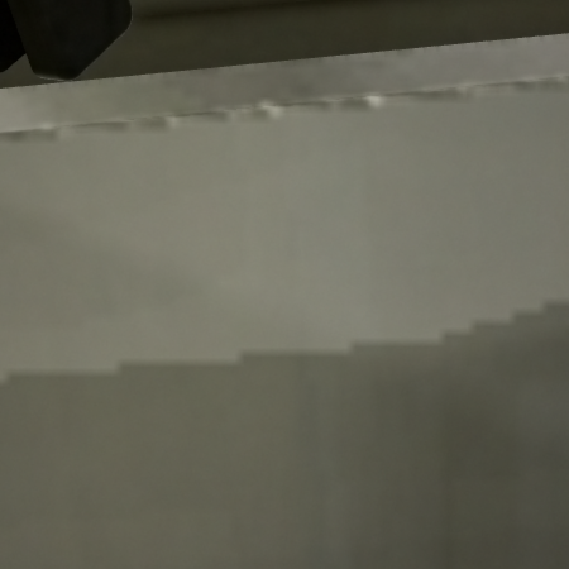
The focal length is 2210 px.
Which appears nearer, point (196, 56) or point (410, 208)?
point (410, 208)

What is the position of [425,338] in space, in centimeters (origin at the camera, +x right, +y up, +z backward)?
(2.1, -0.8, -33.0)

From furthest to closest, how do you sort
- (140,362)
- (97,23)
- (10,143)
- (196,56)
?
(196,56), (97,23), (140,362), (10,143)

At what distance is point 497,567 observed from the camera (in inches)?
13.98

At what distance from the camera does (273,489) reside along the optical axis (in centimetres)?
34.2

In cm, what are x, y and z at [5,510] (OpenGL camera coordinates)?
(-4.3, -3.5, -33.9)

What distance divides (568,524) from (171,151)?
0.09 metres

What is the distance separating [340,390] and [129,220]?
44mm

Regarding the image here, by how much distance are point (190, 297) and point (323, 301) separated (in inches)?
0.77

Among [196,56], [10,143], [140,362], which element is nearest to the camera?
[10,143]

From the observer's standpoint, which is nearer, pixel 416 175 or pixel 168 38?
pixel 416 175

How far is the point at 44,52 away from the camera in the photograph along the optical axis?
0.36 metres

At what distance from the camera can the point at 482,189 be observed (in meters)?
0.32

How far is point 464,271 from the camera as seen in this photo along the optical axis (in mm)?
324

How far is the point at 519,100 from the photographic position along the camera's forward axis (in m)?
0.31

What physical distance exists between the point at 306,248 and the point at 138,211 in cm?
2.5

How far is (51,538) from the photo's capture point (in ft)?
1.12

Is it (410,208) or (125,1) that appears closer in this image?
(410,208)

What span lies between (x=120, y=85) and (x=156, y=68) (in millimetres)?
325

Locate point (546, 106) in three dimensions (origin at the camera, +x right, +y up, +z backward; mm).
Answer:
(37, 25, -310)

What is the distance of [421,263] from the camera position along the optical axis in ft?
1.06

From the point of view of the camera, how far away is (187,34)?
654mm

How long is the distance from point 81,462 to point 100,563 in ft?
0.07
